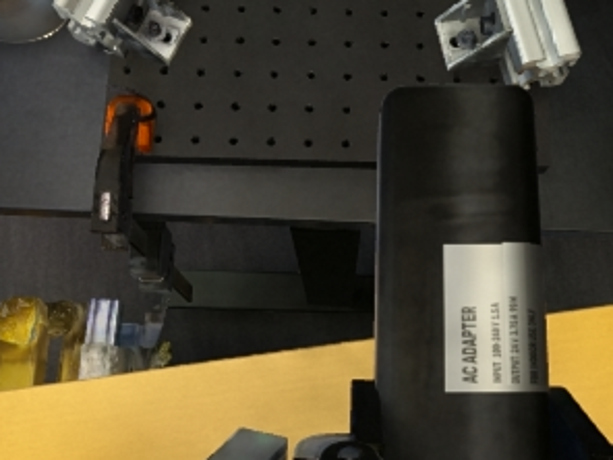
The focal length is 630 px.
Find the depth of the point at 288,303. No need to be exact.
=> 112 cm
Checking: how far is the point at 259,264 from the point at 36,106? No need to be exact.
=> 74 cm
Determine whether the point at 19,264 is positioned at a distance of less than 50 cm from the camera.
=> no
